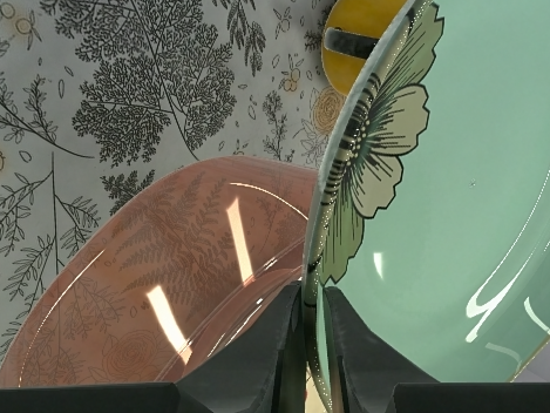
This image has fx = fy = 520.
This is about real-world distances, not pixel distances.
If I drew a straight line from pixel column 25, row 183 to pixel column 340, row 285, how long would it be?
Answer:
My estimate is 192 mm.
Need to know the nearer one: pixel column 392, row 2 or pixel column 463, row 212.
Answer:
Pixel column 463, row 212 is closer.
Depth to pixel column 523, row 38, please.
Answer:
Roughly 179 mm from the viewpoint.
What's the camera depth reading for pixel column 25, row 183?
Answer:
About 277 mm.
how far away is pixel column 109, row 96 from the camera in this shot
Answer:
Approximately 289 mm.
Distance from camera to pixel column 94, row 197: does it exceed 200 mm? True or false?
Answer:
true
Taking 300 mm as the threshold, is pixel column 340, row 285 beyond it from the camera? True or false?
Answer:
false
